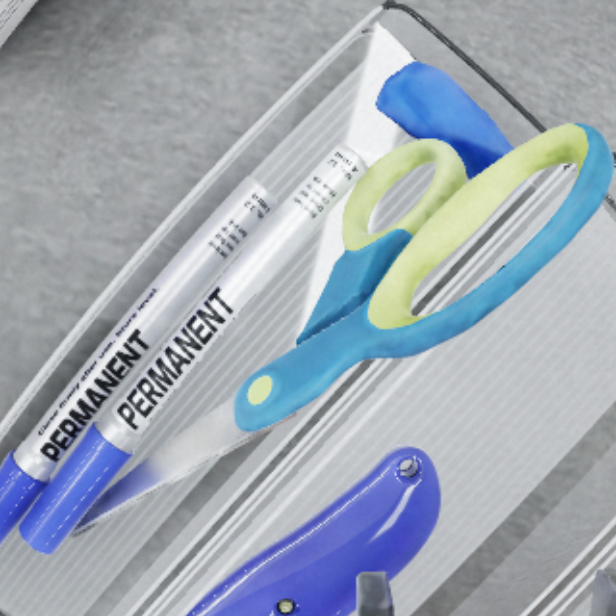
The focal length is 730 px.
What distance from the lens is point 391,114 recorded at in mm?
234

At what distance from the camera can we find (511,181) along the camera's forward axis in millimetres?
194

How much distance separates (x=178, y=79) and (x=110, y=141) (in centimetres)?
3.1

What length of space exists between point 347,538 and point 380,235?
0.09 meters

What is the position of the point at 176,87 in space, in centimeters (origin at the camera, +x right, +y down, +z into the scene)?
(-4.5, -7.7, 24.3)

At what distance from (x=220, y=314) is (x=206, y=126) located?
6.8 centimetres

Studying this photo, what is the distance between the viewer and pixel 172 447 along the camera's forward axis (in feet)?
0.73

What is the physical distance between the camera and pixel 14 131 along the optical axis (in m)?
0.24

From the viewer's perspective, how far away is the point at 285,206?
8.95 inches

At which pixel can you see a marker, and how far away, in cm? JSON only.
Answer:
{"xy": [166, 370], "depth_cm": 22.4}

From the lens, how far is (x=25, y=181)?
0.24 m

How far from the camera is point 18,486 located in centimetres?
21.7

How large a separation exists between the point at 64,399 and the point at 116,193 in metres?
0.07

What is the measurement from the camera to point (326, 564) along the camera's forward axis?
19.4cm

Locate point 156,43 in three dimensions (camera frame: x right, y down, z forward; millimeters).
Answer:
(-51, -93, 241)
